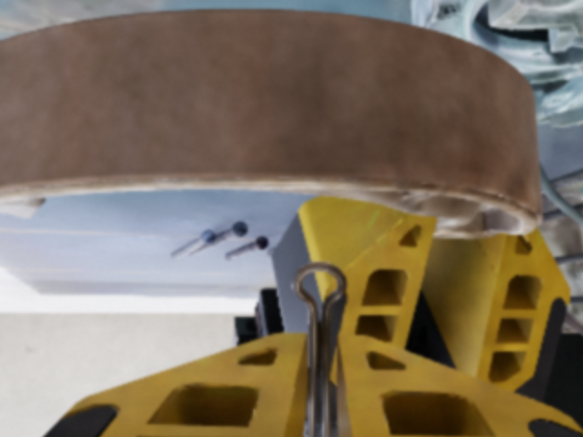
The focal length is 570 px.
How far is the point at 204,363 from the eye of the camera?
0.257ft

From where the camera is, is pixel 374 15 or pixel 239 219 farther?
pixel 239 219

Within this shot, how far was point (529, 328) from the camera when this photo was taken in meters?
0.16

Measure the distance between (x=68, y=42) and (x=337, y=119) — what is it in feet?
0.13

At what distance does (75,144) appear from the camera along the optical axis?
77 millimetres

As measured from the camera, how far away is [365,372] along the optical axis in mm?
75

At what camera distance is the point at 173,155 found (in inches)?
2.94

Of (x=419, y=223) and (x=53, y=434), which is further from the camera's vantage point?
(x=419, y=223)

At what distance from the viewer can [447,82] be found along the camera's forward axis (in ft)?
0.28

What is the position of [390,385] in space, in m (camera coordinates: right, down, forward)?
(0.013, 0.021, 0.071)

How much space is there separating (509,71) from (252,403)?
0.226 feet

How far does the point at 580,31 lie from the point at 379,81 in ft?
0.66

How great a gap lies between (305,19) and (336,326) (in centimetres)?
8.5

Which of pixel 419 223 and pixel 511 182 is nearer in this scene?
pixel 511 182

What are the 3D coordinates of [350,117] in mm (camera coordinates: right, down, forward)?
(8, -14, 78)

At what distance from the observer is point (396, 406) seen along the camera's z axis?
7.1cm

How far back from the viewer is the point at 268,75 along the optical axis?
0.08 metres
